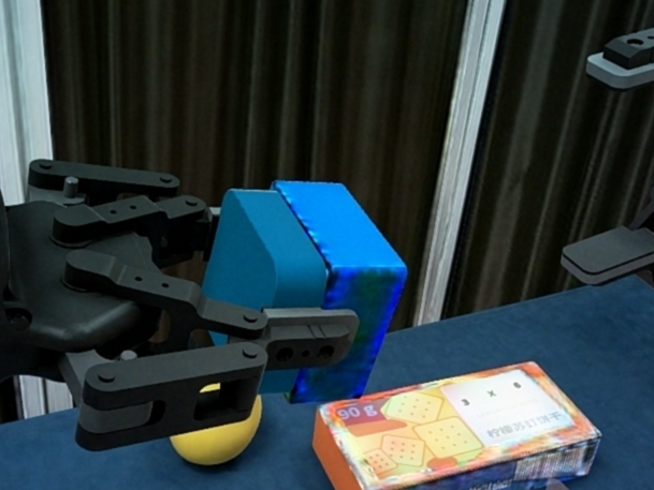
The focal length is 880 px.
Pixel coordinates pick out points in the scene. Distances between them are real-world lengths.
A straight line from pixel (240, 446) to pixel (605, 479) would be 0.30 meters long.
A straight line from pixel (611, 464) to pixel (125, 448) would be 0.39 meters long.
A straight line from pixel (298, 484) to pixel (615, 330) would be 0.39 meters long.
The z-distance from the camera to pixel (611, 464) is 0.72 meters.
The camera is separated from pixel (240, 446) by 0.66 meters.
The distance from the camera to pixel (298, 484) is 0.67 meters.
